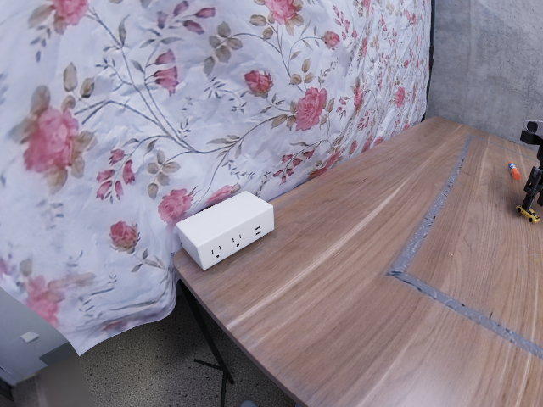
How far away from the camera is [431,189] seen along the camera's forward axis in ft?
1.710

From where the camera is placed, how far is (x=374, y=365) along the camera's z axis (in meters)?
0.222

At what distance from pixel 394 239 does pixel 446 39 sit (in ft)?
4.260

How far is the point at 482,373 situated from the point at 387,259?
0.714 ft

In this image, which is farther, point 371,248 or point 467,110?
point 467,110

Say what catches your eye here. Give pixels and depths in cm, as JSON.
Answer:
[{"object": "white socket box", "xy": [226, 225], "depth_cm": 36.1}]

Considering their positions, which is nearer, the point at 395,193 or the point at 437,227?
the point at 437,227

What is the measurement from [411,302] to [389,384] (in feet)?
0.389

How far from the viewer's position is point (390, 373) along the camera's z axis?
0.690ft

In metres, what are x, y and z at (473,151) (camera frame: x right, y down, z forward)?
(0.748, -0.194, 0.743)

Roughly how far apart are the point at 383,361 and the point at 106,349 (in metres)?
1.360

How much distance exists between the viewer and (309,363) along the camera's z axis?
23.4 centimetres

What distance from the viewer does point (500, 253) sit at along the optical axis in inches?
12.86

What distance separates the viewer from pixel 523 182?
539mm

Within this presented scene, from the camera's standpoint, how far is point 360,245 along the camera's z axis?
38.6cm

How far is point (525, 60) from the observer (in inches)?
26.38

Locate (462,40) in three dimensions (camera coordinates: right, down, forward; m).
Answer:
(0.986, -0.841, 0.884)

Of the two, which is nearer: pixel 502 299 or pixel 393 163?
pixel 502 299
